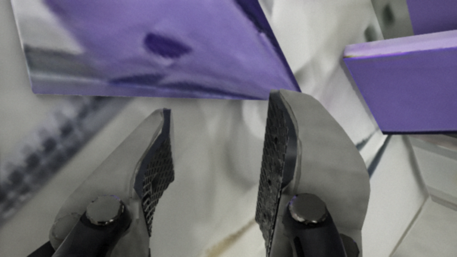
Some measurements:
Report the depth value at the spot at pixel 213,54. Give it in cm. Just the number. 15.9
Along the gripper's pointing direction, would the spot at pixel 223,1 lie beyond a 3 centimeters advance? Write 1 for yes and 0 for no. 1
the depth at the spot at pixel 196,3? Give it in cm. Just the number. 14.9
Sighting down the gripper, is the spot at pixel 223,1 within 3 centimeters of that line? Write 1 for yes and 0 for no. 1
how much to nudge the hand left or right for the spot at pixel 213,54
Give it in cm. Just the number. Count right as positive. -0.6
How far does the spot at pixel 196,3 sit to either side of the jaws? Give it in cm. Just the number. Use signs: + is right. -1.3
